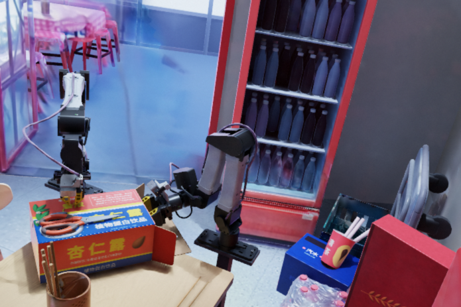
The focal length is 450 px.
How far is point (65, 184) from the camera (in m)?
1.25
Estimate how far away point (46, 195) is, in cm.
288.4
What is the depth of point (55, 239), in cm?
120.7
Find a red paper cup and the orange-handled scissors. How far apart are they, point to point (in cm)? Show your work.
Red paper cup: at (335, 247), depth ≈ 196.8 cm
Orange-handled scissors: at (69, 226), depth ≈ 124.6 cm
Difference across the image ≈ 89.3 cm
Depth difference = 196.8 - 124.6 = 72.2 cm
Straight-line distance = √(difference across the image² + depth difference²) = √(89.3² + 72.2²) = 114.8 cm
